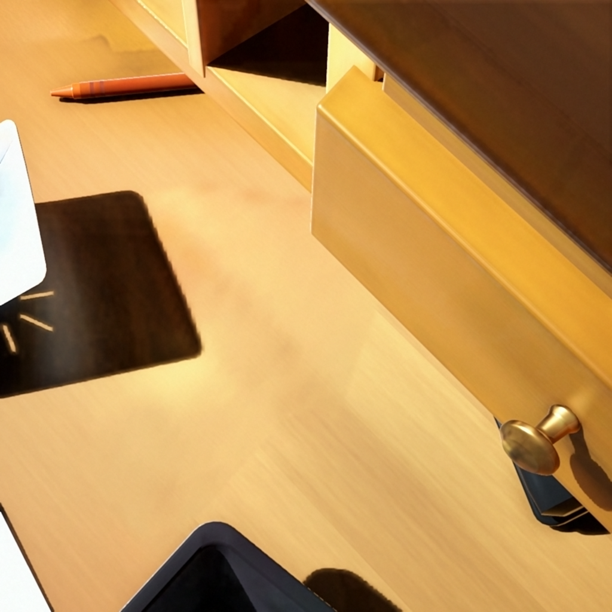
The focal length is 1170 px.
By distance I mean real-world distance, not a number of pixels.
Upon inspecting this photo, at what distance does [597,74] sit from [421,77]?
0.03 m

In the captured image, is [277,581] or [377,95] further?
[277,581]

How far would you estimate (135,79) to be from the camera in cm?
58.9

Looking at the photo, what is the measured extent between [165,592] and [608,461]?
200 millimetres

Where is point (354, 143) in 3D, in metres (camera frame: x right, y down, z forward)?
(0.013, -0.044, 0.318)

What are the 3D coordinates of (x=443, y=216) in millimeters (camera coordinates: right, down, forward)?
(36, -23, 308)

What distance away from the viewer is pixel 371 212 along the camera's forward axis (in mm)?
339

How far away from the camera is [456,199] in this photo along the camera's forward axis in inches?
12.17

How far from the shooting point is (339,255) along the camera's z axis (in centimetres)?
38.4

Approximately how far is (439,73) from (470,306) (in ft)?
0.51

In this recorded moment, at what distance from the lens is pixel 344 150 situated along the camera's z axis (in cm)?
32.6

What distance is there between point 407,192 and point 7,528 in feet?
0.91

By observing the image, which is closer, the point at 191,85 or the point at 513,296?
the point at 513,296

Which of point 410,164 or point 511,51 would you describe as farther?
point 410,164

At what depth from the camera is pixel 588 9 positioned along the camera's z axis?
160 millimetres

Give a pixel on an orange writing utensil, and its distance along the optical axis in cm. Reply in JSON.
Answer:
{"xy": [83, 91], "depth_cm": 58.7}

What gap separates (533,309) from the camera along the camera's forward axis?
298 millimetres

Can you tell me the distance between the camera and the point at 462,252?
0.31 metres
